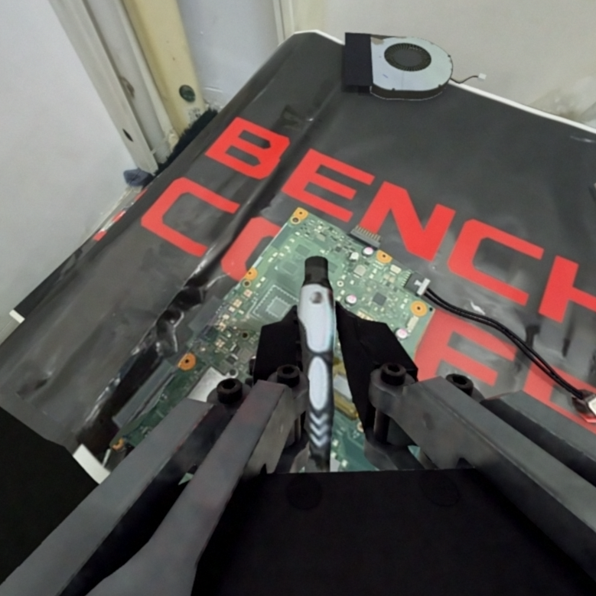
excess range of the grey laptop fan located at 425,65 relative to the black cable located at 584,402: 11.2 cm
camera range to pixel 476,592: 3.1 cm
pixel 427,310 z-depth: 18.3 cm
pixel 413,371 or pixel 408,39 in front: Pixel 413,371
pixel 317,512 camera distance: 3.9 cm
